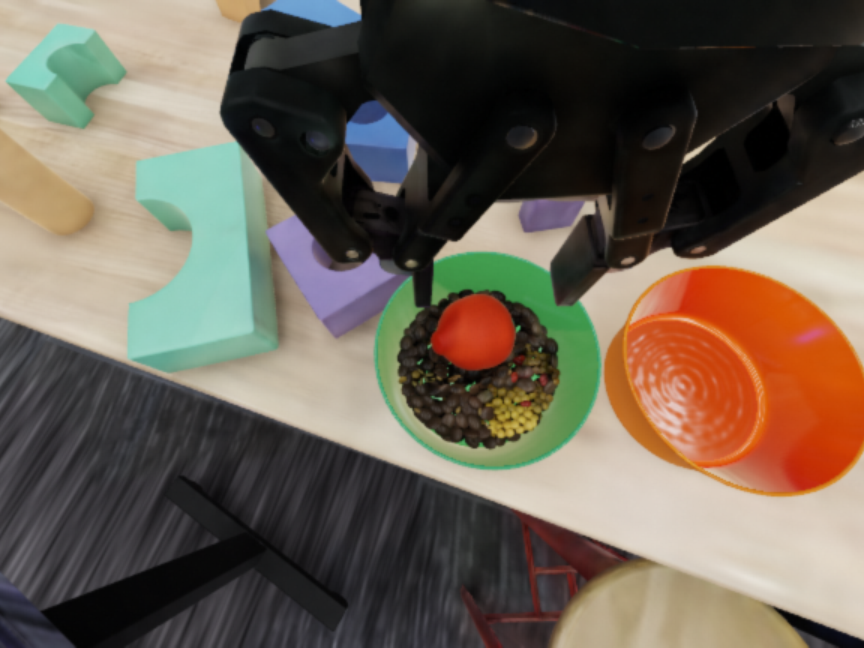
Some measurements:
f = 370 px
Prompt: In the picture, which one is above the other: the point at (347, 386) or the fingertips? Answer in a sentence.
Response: In the picture, the fingertips are above the point at (347, 386).

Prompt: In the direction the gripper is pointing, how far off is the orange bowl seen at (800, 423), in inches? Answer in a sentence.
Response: Measured along the approach axis, the fingertips are short of the orange bowl seen at (800, 423) by 2.4 inches.

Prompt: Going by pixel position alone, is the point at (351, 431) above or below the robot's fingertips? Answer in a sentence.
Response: In the frame, the point at (351, 431) is below the robot's fingertips.

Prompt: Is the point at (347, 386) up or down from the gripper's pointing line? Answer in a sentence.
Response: In gripper coordinates, pointing straight at the point at (347, 386) requires the gripper to move down.

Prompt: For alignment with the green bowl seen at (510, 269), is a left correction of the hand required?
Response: No.

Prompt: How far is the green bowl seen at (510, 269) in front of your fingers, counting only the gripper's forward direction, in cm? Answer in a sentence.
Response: To be level with the green bowl seen at (510, 269), the gripper must still advance 4.5 centimeters.

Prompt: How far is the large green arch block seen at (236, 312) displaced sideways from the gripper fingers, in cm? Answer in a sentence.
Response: Lining my fingers up with the large green arch block seen at (236, 312) takes a sideways move of 14.2 centimeters to the left.

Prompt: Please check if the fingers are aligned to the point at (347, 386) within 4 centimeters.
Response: No.

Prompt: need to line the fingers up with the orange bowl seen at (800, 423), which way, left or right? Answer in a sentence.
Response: The orange bowl seen at (800, 423) lies to the gripper's right.

